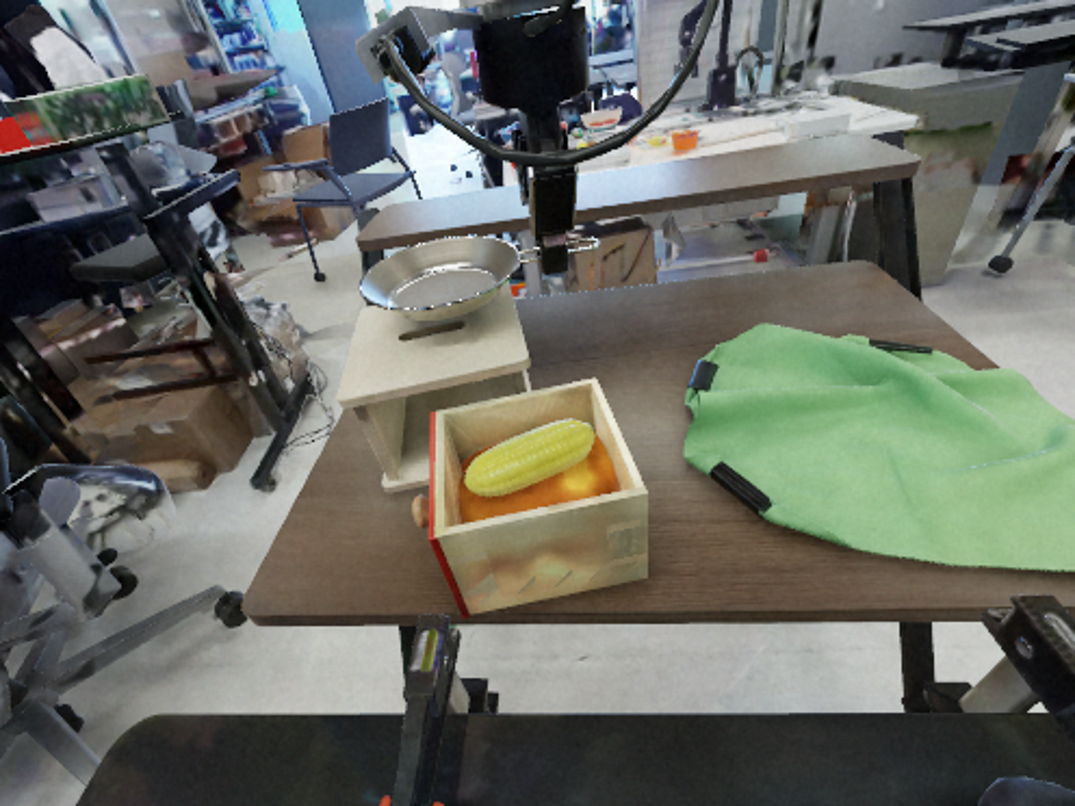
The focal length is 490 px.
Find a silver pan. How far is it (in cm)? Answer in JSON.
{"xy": [395, 280], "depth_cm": 44.6}
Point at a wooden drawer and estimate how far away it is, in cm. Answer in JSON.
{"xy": [510, 553], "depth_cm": 29.6}
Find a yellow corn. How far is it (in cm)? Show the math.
Location: (562, 443)
Edge pixels: (466, 483), (593, 432)
Span in pixels = sqrt((593 - 466)^2 + (483 - 432)^2) = 137 px
Real span ≈ 9.2 cm
Distance from the camera = focal length * real span / span in pixels = 490 * 9.2 / 137 = 32.9 cm
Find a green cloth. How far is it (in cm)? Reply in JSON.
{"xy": [907, 453], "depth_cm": 36.8}
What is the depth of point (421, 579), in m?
0.359
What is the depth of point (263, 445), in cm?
165.1
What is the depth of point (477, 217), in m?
0.592
